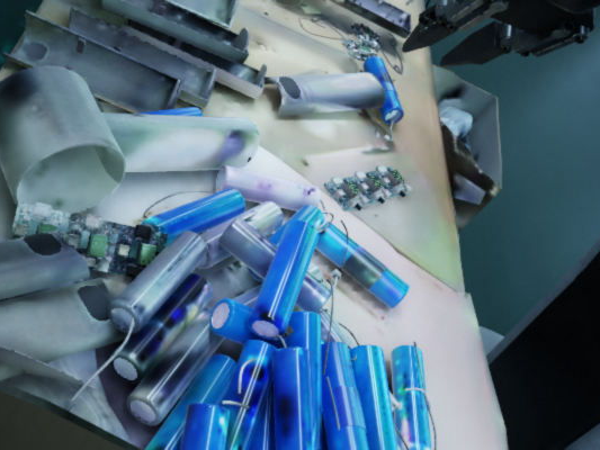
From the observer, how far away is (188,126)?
39.3 cm

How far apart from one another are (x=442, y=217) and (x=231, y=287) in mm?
202

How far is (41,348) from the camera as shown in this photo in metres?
0.29

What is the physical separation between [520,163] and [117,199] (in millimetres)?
1906

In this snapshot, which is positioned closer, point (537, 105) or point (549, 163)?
point (549, 163)

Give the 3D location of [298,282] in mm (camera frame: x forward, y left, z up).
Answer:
(341, 1, -28)

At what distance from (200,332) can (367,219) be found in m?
0.18

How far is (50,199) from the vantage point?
0.36 metres

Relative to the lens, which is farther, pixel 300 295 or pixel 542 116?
pixel 542 116

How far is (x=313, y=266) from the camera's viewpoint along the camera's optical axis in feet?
1.31

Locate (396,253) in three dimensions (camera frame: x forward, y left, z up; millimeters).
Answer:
(471, -64, -19)

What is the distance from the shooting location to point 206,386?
31.9 cm

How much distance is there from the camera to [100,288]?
0.33 metres

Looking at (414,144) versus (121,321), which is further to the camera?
(414,144)

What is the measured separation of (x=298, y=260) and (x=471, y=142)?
37.73 inches

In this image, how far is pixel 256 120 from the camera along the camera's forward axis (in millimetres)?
491

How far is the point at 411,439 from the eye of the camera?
0.36 m
